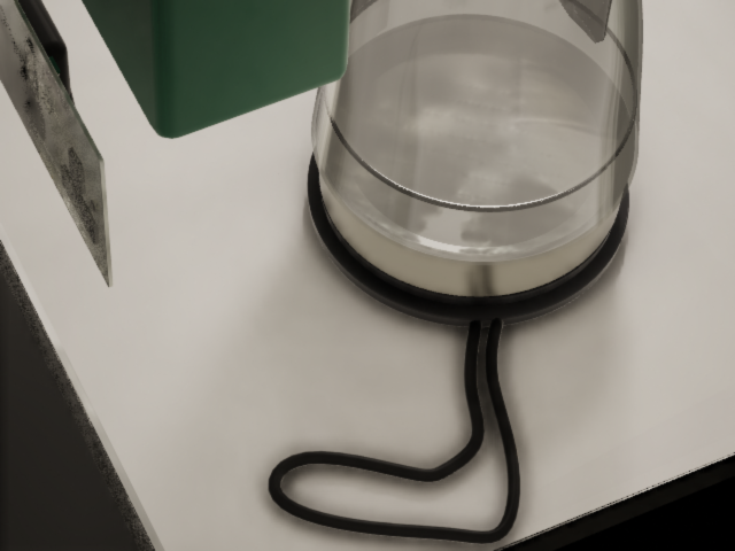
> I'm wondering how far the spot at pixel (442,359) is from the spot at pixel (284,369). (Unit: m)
0.08 meters
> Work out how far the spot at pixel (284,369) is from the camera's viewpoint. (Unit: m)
1.27 meters
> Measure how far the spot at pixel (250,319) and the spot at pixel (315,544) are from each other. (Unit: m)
0.13 meters
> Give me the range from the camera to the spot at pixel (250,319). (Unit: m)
1.29 meters
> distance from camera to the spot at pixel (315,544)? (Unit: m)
1.21 meters
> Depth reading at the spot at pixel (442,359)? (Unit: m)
1.28 meters
